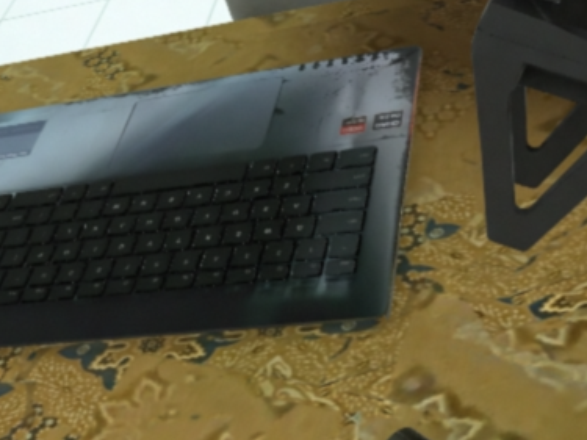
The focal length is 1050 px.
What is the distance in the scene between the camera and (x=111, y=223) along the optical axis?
622 mm

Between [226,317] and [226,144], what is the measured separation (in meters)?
0.151

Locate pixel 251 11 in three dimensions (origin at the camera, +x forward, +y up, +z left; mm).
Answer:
(807, 158, 32)

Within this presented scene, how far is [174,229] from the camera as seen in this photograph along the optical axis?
60.0 centimetres

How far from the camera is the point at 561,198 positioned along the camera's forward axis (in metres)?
0.355

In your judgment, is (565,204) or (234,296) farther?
(234,296)

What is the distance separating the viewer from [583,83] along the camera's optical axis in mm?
332

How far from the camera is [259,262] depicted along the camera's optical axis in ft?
1.829

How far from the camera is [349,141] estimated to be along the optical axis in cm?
61.5

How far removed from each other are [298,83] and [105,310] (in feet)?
0.674

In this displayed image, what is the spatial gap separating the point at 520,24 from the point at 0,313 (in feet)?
1.218

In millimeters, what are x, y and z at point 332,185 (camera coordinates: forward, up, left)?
(586, 19, -22)

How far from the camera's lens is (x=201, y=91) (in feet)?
2.312

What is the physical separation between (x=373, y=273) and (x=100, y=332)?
0.148 meters

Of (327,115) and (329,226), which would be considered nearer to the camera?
(329,226)

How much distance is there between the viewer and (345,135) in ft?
2.037

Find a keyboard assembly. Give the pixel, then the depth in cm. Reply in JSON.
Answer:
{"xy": [41, 194], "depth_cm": 66.4}

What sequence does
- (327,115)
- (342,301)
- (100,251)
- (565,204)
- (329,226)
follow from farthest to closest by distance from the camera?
(327,115), (100,251), (329,226), (342,301), (565,204)
